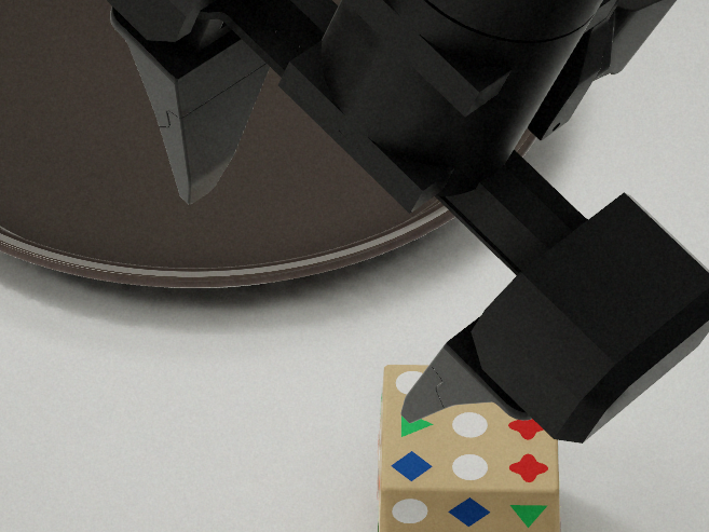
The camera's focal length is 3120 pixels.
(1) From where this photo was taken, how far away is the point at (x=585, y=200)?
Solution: 115.0 centimetres
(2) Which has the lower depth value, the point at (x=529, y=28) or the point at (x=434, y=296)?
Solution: The point at (x=529, y=28)
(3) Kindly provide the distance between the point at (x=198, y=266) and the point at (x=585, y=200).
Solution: 14.7 centimetres
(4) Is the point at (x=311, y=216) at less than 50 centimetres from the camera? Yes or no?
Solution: No
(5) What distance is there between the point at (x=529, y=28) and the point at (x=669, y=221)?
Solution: 41.1 centimetres
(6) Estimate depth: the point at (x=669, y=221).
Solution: 114.2 centimetres
